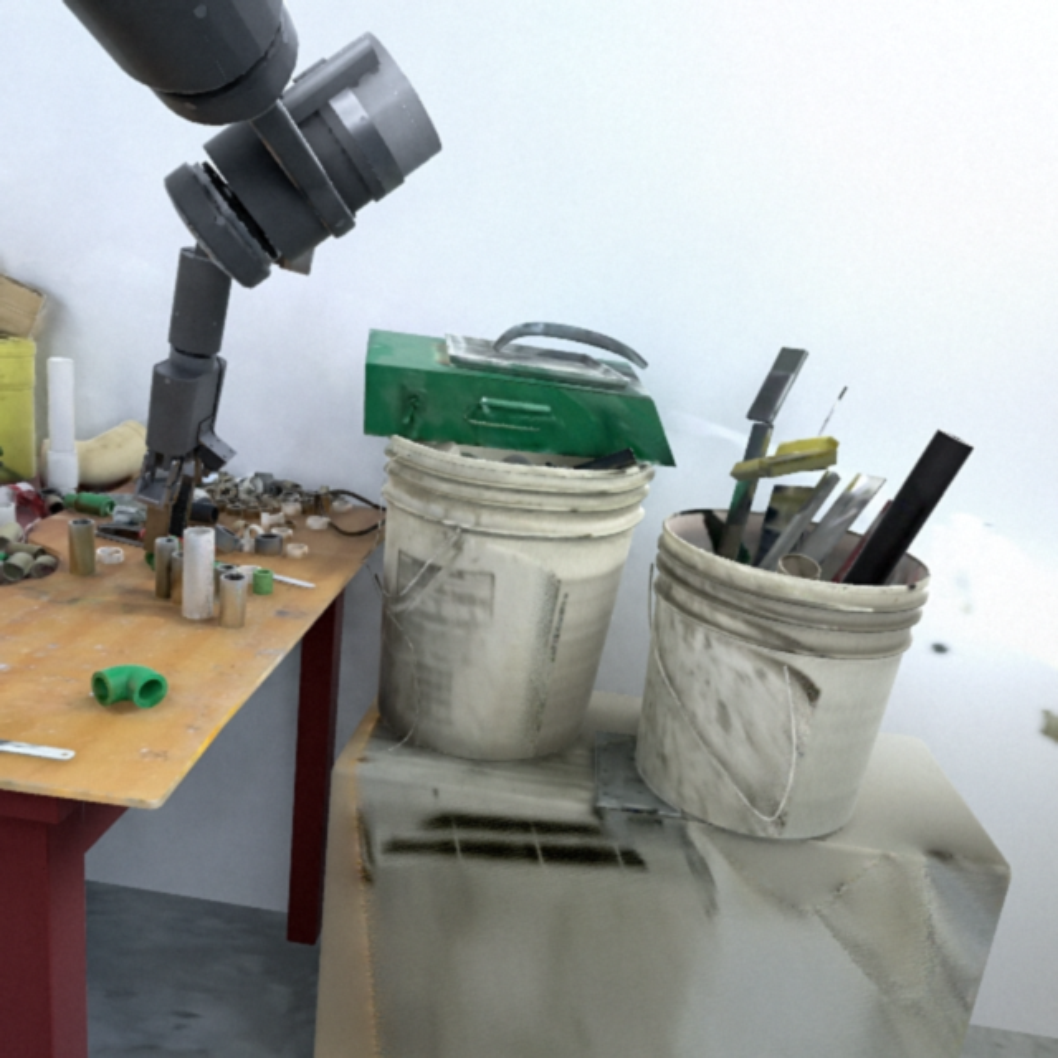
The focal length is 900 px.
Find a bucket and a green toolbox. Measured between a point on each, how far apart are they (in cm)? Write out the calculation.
Bucket: pixel (774, 686), depth ~ 91.7 cm
Green toolbox: pixel (536, 424), depth ~ 106.0 cm
Gap in the image plane ~ 37.5 cm
Depth gap = 106.0 - 91.7 = 14.3 cm
Distance = sqrt(gap in the image plane**2 + depth gap**2) = sqrt(37.5**2 + 14.3**2) = 40.1 cm
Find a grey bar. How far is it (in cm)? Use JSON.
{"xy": [860, 493], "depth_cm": 103.4}
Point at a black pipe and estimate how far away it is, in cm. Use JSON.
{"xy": [924, 490], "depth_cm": 86.1}
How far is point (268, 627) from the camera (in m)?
0.86
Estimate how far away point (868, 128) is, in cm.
117.4
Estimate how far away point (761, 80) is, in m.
1.17
